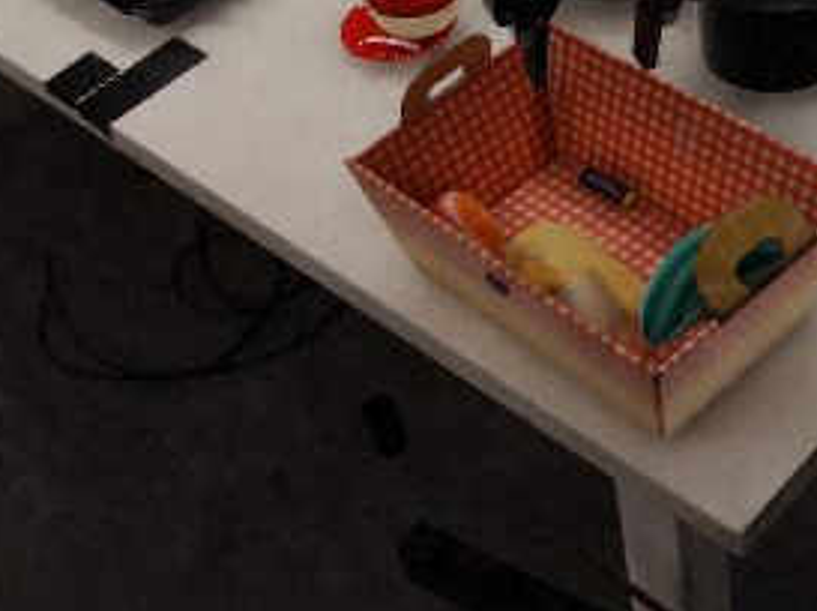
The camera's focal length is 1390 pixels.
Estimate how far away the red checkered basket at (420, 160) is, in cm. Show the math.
Actual size ≈ 27.4 cm
Opposite edges: (419, 72), (786, 329)
Size in pixels = √((786 - 419)² + (329 - 72)²) = 448 px
Distance = focal length · actual size / size in pixels = 1390 · 27.4 / 448 = 85.0 cm
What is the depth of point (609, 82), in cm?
91.0
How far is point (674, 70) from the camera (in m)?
1.03
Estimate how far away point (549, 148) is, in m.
0.97
